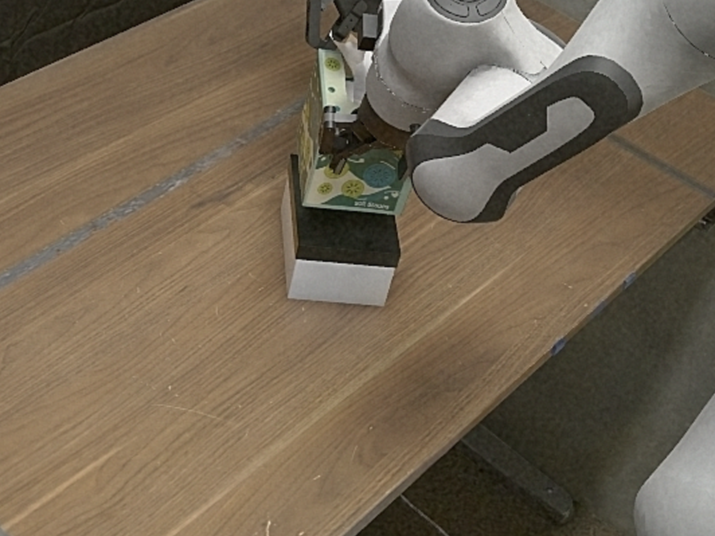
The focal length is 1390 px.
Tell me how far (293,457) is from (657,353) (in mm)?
1097

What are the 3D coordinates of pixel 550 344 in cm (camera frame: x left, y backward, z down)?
(-21.8, -157.4, 8.7)

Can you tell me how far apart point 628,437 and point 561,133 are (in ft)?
4.932

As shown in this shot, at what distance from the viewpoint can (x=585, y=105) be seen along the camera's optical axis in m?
0.994

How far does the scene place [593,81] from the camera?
3.206ft

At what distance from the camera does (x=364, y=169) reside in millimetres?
1462

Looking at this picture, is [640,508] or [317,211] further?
[317,211]

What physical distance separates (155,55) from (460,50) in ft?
2.613

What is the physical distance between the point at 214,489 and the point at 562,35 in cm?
104.7

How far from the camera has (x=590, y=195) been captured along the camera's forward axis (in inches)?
70.92

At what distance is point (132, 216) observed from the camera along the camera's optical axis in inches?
62.77

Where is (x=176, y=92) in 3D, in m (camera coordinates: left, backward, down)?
(0.234, -1.791, -0.228)

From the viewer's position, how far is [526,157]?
105.9cm

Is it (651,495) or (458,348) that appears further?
(458,348)

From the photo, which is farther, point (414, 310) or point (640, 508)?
point (414, 310)

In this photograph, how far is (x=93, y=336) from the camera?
4.737 feet

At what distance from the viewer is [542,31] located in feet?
3.847

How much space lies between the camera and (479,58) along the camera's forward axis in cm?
115.2

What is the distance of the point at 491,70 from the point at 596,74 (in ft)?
0.612

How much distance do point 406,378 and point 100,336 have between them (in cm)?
32.8

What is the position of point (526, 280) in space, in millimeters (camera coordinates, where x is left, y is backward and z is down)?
(-200, -1650, 14)
